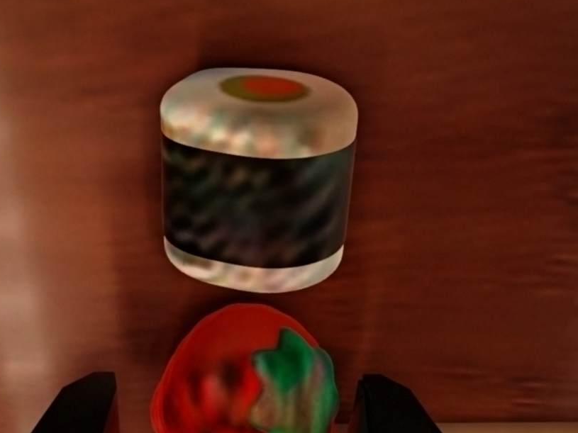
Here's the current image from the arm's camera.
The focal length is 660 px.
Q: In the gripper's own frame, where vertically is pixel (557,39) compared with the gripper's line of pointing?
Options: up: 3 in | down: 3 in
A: up: 3 in
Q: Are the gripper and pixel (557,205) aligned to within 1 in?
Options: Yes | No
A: No
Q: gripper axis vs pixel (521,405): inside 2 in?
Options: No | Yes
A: No
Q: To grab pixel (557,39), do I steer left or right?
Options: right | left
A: right
